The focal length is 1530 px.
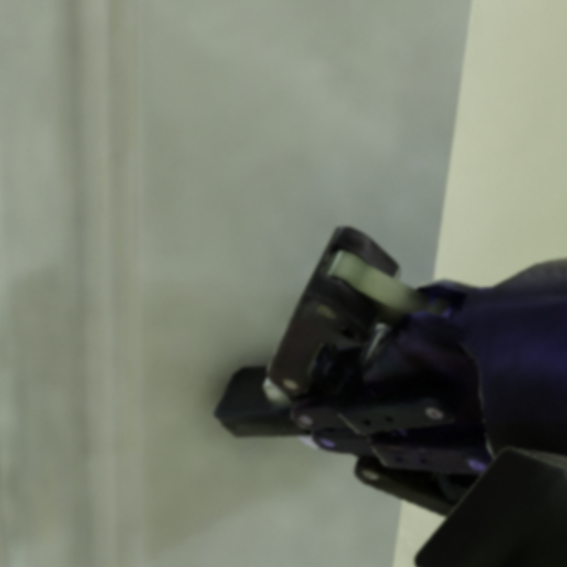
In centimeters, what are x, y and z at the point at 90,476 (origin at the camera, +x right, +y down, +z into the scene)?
(-7.0, 7.0, 55.4)

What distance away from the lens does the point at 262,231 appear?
1.617 feet

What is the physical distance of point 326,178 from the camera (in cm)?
48.6

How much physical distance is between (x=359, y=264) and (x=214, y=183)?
0.219 feet

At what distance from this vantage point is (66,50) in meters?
0.453

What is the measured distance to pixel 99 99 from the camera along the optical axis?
0.460 meters

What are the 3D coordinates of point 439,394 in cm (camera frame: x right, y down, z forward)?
(4.5, 3.2, 43.7)

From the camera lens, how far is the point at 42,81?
0.455 m

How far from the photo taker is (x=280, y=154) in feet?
1.565

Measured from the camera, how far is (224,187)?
0.480 m

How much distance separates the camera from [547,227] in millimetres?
818

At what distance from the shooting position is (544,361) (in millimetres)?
398

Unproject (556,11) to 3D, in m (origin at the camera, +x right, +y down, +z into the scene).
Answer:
(0.131, -0.130, 0.736)

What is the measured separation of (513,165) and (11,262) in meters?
0.362
